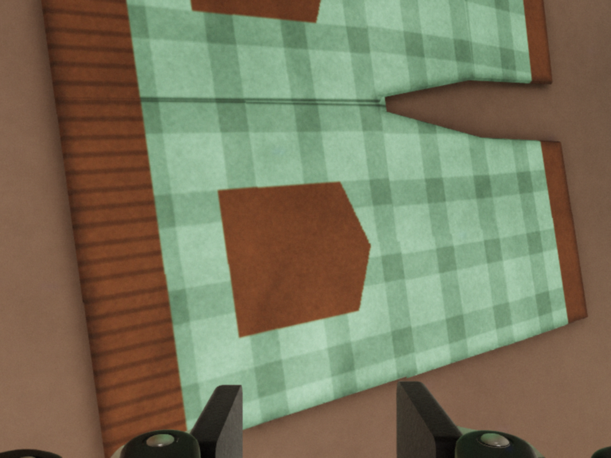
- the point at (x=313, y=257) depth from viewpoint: 9.9 inches.
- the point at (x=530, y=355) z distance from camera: 13.2 inches.
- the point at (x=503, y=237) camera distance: 12.7 inches.
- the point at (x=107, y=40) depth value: 8.3 inches.
